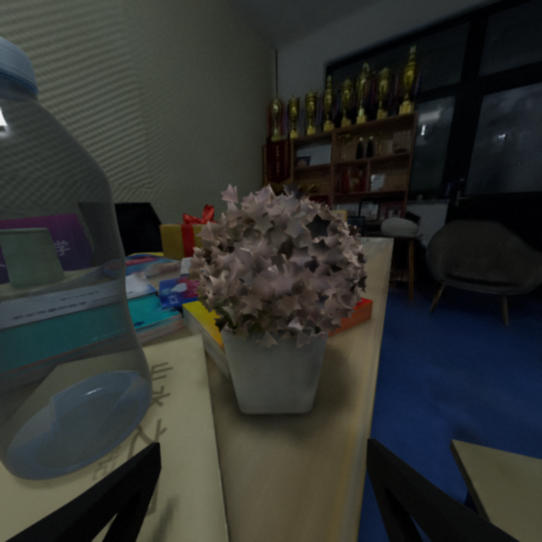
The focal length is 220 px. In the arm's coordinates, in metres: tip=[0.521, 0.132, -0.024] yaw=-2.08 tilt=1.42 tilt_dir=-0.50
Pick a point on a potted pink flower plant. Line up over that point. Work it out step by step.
Potted pink flower plant: at (268, 269)
Going straight down, the gripper lands at: (265, 533)
Offset right in the picture ≈ 0.004 m
Offset up in the picture ≈ 0.034 m
Picture right, in the arm's axes = (cos(yaw), sin(yaw)) = (cos(-2.08), sin(-2.08)) = (-0.487, -0.873)
Picture up, in the arm's axes = (-sin(yaw), cos(yaw)) = (0.873, -0.487)
Move = offset right · picture right + offset up · picture up = 0.004 · (-0.487, -0.873) + 0.034 · (0.873, -0.487) = (0.028, -0.020) m
Goal = tip + move = (0.521, 0.132) + (0.028, -0.020) = (0.549, 0.112) m
Distance to move = √(0.028² + (-0.020)²) = 0.034 m
Lined up to begin with (within 0.02 m)? 0.034 ≥ 0.02, so no
